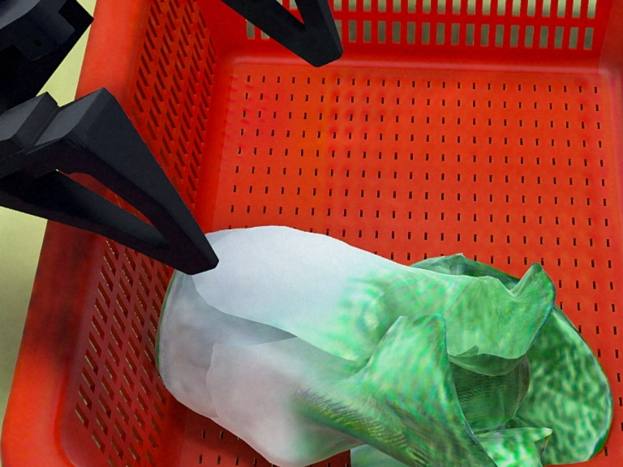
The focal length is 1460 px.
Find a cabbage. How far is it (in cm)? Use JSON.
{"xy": [434, 385], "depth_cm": 48.1}
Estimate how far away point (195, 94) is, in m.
0.674
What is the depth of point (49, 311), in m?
0.508
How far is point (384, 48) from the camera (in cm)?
71.8
